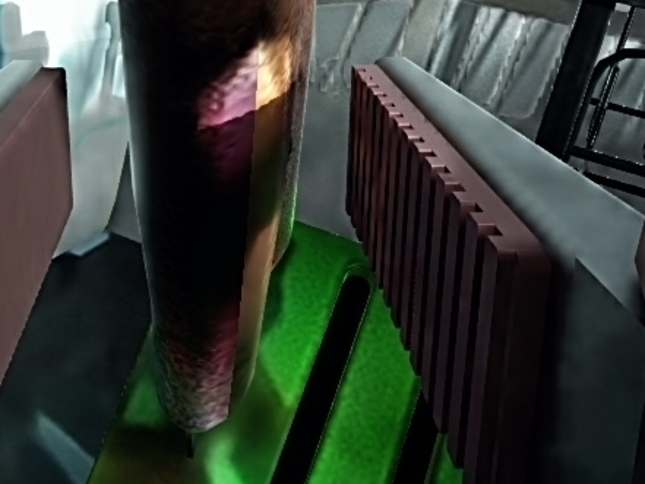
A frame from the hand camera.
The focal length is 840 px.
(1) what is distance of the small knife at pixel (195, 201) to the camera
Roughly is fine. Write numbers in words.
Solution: eleven centimetres
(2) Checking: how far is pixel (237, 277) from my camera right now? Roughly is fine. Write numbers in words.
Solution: thirteen centimetres
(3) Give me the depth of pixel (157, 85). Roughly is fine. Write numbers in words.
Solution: nine centimetres
